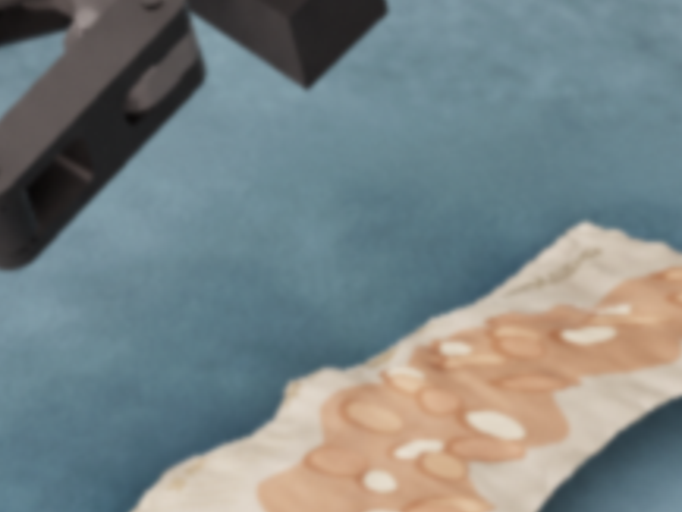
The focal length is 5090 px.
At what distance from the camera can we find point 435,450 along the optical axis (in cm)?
125.2

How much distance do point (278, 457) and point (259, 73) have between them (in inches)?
6.54

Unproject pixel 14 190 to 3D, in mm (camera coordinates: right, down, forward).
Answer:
(-60, -12, 939)

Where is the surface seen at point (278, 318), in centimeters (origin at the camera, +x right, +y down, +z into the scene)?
(-1.6, 1.6, 131.1)

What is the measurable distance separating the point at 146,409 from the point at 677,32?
21.9cm

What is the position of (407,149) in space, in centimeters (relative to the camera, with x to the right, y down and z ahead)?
(1.8, -2.9, 136.4)

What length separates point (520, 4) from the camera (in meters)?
1.413

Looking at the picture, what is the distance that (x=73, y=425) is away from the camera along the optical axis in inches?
50.13

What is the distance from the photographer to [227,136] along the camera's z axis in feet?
4.456

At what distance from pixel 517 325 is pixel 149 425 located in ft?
0.317

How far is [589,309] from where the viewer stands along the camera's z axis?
1.310 meters

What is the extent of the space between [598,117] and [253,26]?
347 mm

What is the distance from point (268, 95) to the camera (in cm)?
137.2

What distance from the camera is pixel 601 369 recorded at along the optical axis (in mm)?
1283

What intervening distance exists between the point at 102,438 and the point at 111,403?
0.013 meters

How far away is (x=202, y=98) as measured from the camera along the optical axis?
136.7cm

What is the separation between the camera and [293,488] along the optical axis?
123.8 centimetres
